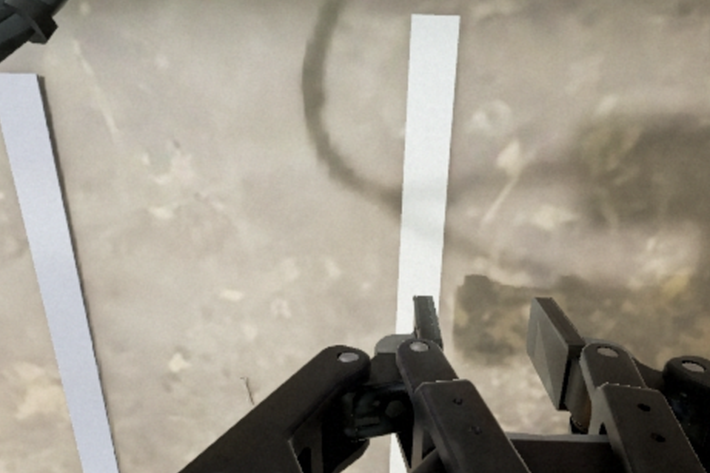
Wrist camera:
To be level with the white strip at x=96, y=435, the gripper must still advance 4.7 centimetres.
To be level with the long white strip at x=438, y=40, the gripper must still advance 4.7 centimetres.
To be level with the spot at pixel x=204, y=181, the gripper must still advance 4.9 centimetres.
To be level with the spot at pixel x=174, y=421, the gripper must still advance 4.9 centimetres.
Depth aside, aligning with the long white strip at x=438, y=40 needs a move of 1.5 centimetres left and 9.6 centimetres up.
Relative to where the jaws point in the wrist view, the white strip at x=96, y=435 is 9.3 centimetres down.
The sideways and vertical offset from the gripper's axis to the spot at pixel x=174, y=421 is 14.5 centimetres left and 8.4 centimetres down.
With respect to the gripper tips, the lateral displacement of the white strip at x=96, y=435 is 18.8 centimetres left.
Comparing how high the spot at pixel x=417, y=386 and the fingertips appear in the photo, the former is lower.
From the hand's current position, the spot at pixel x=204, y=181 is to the left.
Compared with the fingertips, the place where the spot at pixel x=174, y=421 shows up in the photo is lower.
